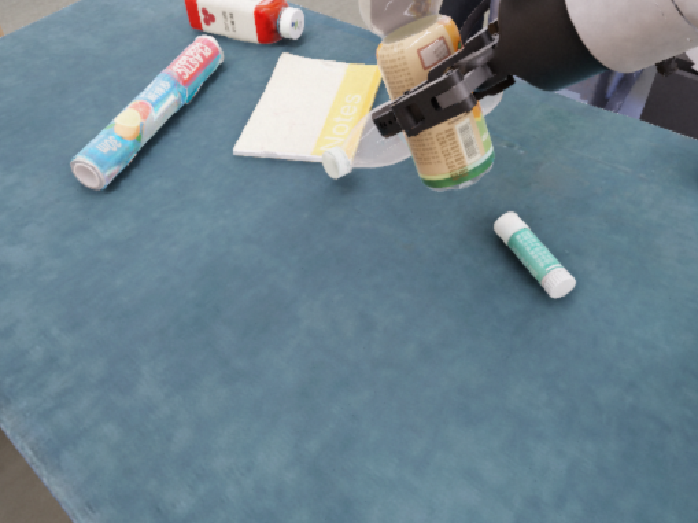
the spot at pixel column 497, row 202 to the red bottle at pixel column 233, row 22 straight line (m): 0.504
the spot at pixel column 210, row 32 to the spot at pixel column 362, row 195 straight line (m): 0.457
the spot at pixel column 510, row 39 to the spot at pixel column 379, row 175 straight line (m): 0.326
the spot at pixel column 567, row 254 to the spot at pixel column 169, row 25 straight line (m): 0.731
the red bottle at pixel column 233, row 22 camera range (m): 0.912
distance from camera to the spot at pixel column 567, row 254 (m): 0.602
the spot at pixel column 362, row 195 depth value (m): 0.675
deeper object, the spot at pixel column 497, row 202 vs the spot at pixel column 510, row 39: spot at pixel column 497, row 202
